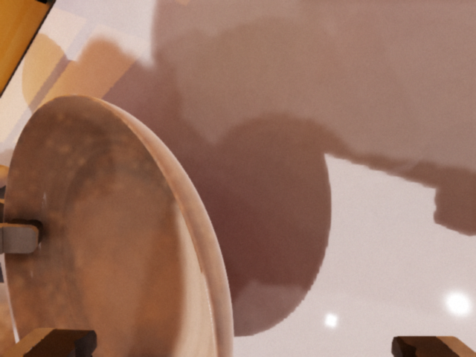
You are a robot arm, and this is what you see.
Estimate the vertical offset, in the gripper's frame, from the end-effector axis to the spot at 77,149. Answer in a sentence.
In the wrist view, the vertical jog that puts the tool tip in line with the spot at 77,149 is 0.060 meters up.
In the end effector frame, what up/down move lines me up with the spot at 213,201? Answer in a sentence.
Looking through the wrist camera, the vertical separation between the gripper's forward line and the spot at 213,201 is 0.025 meters up.
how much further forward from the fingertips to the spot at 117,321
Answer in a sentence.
Ignoring sideways offset, the spot at 117,321 is ahead of the fingertips along the approach axis by 0.097 meters.
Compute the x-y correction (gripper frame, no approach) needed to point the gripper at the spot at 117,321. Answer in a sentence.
In the gripper's own frame, pointing the fingers straight at the spot at 117,321 calls for a shift of 0.073 meters left and 0.041 meters down.
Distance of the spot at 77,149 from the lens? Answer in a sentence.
The depth of the spot at 77,149 is 0.186 meters.
